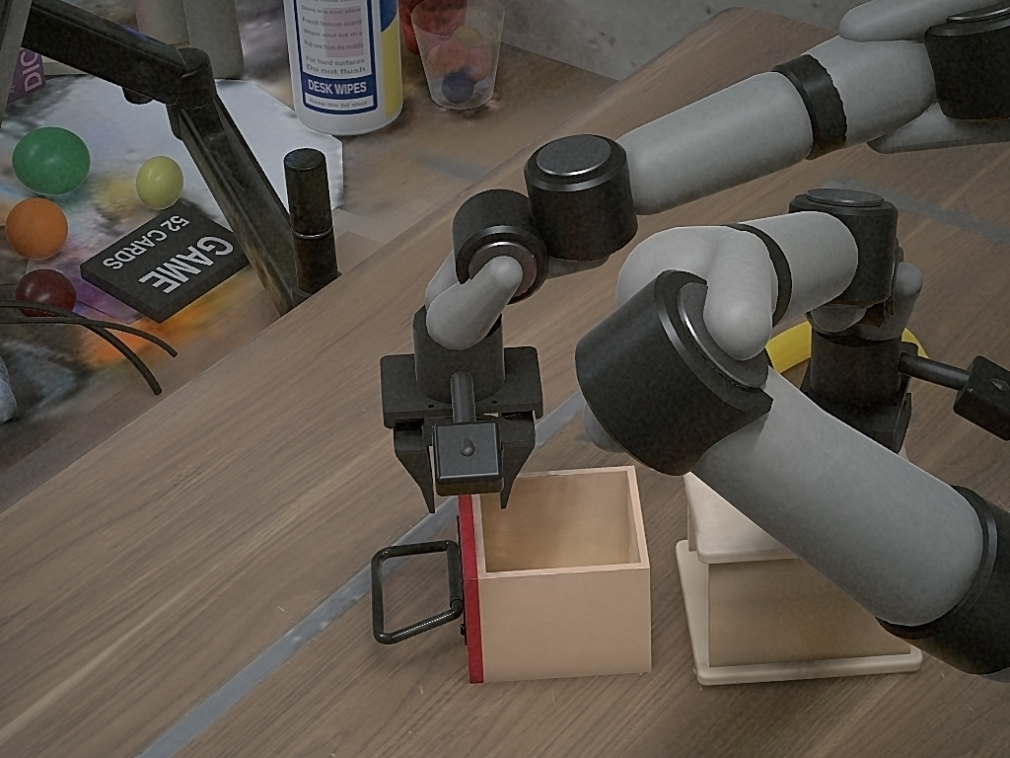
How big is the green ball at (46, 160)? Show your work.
Physical span ≈ 7.2 cm
Opposite edges: (11, 160), (90, 160)
Apparent span = 90 - 11 = 79 px
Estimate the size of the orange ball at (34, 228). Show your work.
Physical span ≈ 5.6 cm
Opposite edges: (5, 228), (68, 228)
Apparent span = 68 - 5 = 63 px
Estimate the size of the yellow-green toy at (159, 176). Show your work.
Physical span ≈ 4.9 cm
Opposite edges: (159, 155), (159, 208)
Apparent span = 208 - 155 = 53 px
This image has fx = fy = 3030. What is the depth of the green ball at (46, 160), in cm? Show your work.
Depth = focal length × physical span / apparent span = 3030 × 7.2 / 79 = 276.2 cm
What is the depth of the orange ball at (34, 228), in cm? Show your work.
Depth = focal length × physical span / apparent span = 3030 × 5.6 / 63 = 269.3 cm
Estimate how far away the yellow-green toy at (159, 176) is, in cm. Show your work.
Depth = focal length × physical span / apparent span = 3030 × 4.9 / 53 = 280.1 cm
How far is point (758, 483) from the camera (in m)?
1.523
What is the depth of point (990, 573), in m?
1.582
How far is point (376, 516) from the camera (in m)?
2.172
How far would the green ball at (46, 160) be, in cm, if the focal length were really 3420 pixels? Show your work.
Depth = focal length × physical span / apparent span = 3420 × 7.2 / 79 = 311.7 cm
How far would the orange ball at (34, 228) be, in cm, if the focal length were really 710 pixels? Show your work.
Depth = focal length × physical span / apparent span = 710 × 5.6 / 63 = 63.1 cm
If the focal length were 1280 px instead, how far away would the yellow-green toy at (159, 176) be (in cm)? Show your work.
Depth = focal length × physical span / apparent span = 1280 × 4.9 / 53 = 118.3 cm
